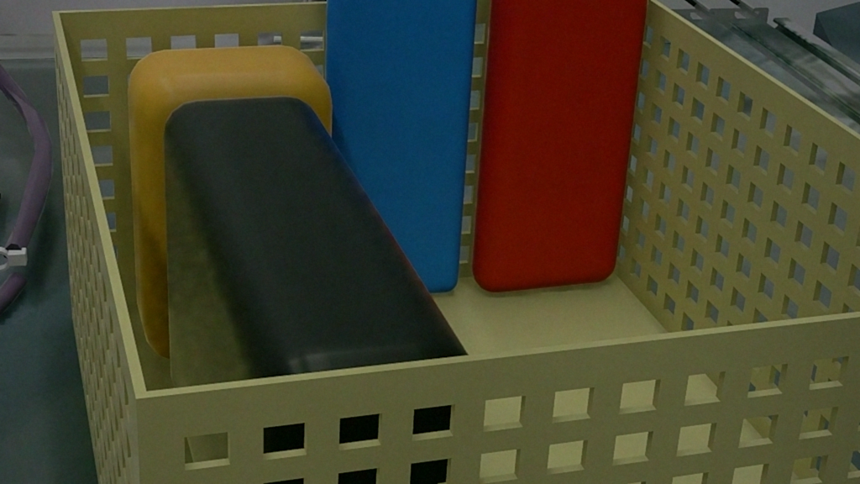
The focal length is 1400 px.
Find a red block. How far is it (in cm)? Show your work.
Location: (526, 241)
Opposite edges: (480, 140), (629, 150)
Span in the image = √((629 - 480)² + (150 - 140)²) = 149 px
Real span ≈ 5.4 cm
Distance from the camera = focal length × real span / span in the image = 1400 × 5.4 / 149 = 50.7 cm
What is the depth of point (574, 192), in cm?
49.3
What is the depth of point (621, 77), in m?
0.479
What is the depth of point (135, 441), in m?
0.249
